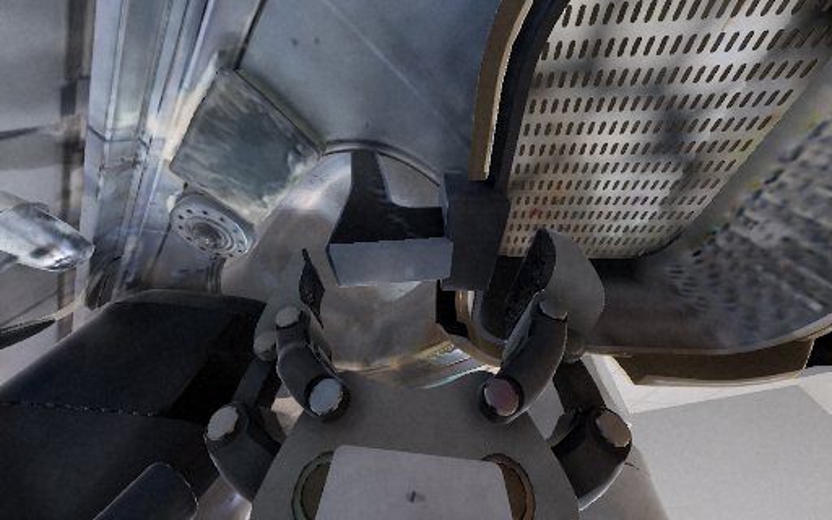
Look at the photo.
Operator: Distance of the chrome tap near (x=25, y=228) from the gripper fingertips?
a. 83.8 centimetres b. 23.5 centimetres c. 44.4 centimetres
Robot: b. 23.5 centimetres
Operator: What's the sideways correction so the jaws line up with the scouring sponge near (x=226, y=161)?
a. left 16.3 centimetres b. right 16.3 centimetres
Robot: a. left 16.3 centimetres
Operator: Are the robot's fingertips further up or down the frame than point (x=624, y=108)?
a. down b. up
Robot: a. down
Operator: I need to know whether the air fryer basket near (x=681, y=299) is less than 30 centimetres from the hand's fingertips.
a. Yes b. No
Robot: a. Yes
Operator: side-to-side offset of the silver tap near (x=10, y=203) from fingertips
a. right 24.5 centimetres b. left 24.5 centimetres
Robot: b. left 24.5 centimetres
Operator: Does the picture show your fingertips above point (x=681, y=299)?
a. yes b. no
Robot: a. yes
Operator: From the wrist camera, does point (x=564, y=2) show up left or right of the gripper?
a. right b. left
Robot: a. right
